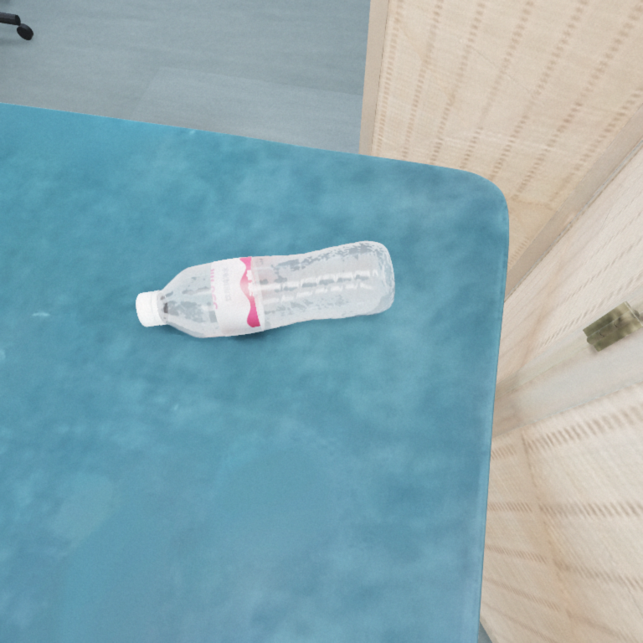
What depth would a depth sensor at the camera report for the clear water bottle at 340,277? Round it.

13 inches.

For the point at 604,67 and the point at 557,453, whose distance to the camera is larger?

The point at 604,67.

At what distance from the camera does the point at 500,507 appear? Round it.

21 inches.

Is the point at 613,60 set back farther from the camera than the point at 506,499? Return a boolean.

True

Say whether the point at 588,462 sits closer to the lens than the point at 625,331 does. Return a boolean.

False

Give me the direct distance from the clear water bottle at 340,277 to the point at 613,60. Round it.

23 inches.

